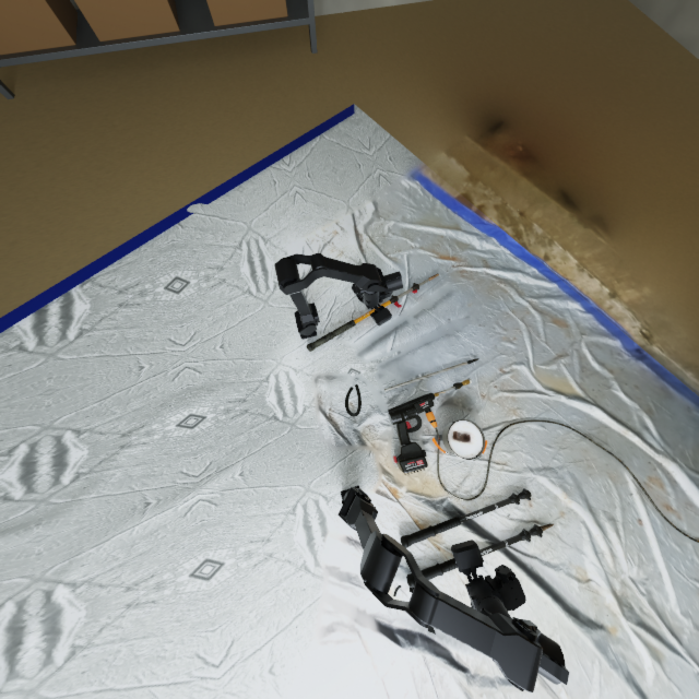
Is it the black trekking pole seen at column 536, row 531 or the surface at column 261, row 2 that's closer to the camera?
The black trekking pole seen at column 536, row 531.
Of the metal pot seen at column 473, row 451 and the surface at column 73, row 273, which lies nearer to the camera?
The metal pot seen at column 473, row 451.
How far is the cordless pressure washer gun seen at column 415, row 459 from where the picture was taken?
Approximately 81.8 cm.
Can you tell how far the surface at column 293, row 272 is from the camera?
Approximately 63.3 cm.
How far does the surface at column 62, row 282 lie from the point of view of this shot?
Approximately 107.6 cm.
Which is closer to where the photo was taken from, the surface at column 359, row 533 or the surface at column 127, row 245?
The surface at column 359, row 533.
